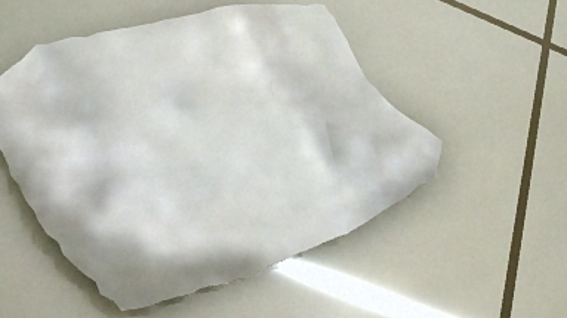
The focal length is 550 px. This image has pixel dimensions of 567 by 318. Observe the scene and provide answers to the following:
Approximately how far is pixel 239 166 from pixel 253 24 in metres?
0.043

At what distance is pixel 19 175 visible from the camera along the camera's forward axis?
0.421 feet

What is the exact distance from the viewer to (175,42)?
5.81 inches

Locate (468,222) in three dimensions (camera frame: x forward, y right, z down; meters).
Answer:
(0.150, 0.052, 0.018)

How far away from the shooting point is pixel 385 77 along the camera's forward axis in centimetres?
16.3

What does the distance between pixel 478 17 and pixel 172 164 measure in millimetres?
113

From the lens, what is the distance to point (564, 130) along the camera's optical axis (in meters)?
0.168

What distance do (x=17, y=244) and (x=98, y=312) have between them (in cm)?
2.4

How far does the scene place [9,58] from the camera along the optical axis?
145mm

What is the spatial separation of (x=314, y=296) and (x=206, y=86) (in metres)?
0.061

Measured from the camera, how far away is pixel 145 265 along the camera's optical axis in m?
0.127

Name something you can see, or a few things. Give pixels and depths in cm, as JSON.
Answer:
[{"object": "white paper scrap", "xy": [193, 139], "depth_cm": 14.1}]

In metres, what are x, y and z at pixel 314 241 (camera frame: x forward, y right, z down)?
(0.134, 0.008, 0.020)

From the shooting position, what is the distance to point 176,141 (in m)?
0.141

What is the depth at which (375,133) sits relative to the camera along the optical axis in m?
0.150
